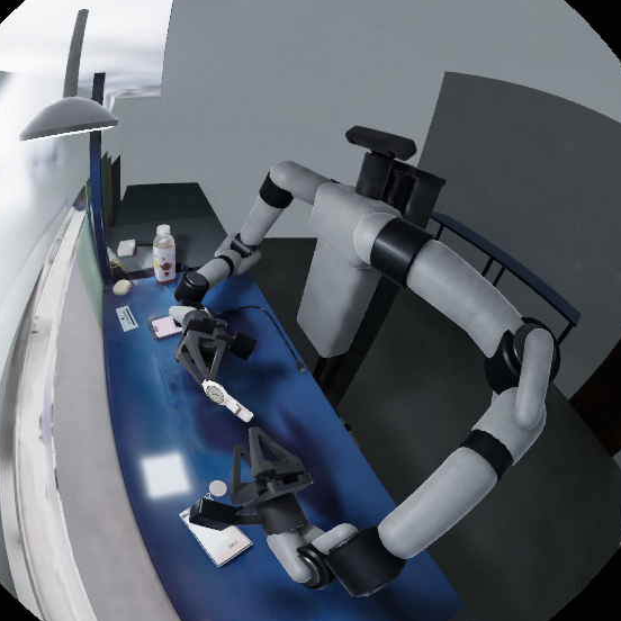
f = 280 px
The direct distance between the tea drink bottle at 161,269 and the point at 293,529 works out to seventy-three centimetres.
Measured from the camera, the tea drink bottle at 161,269 is seventy-three centimetres away.
distance from the white wristwatch at 223,396 to the point at 444,294 is roughly thirty-three centimetres
In the depth comparison of the point at 167,210 and the white wristwatch at 223,396, the closer one is the white wristwatch at 223,396.
